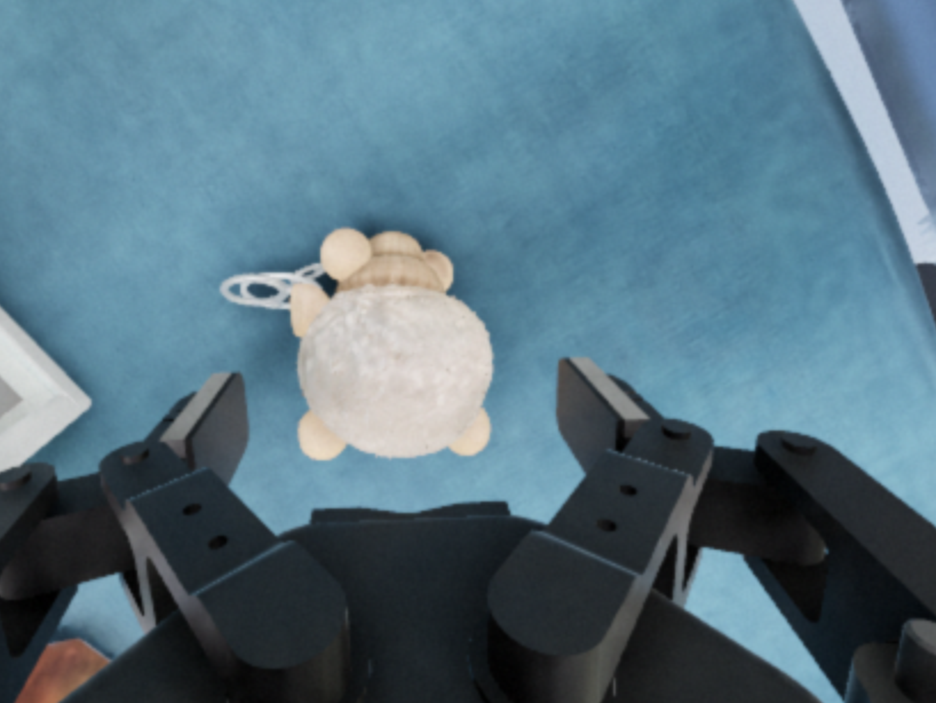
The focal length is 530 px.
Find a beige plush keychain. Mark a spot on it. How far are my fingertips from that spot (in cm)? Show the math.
Where the fingertips would meet: pixel (401, 389), depth ≈ 15.0 cm
Beige plush keychain: pixel (394, 378), depth ≈ 14.4 cm
Ahead = object depth - fingertip depth = 14.4 - 15.0 = -0.6 cm
Right of the fingertips ≈ -0.2 cm
Down from the fingertips ≈ -0.4 cm
Total distance = √(ahead² + right² + down²) = √((-0.6)² + (-0.2)² + (-0.4)²) = 0.7 cm
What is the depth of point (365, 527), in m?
0.08
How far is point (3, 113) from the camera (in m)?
0.19
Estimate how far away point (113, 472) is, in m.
0.09
